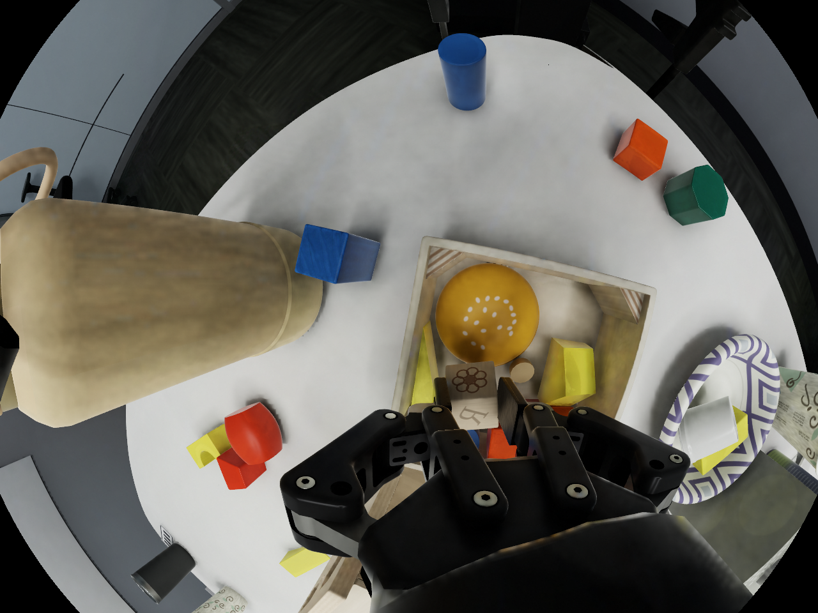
Aligning with the blue block at (331, 253). Lateral correction? Vertical correction?
left by 77 mm, up by 76 mm

Where is the toy burger bun at (480, 296) vertically relative to where my hand is pointing, in the wrist camera image?
up by 50 mm

How long is a straight line from the fingertips to the red rounded block at (254, 446)?
186 mm

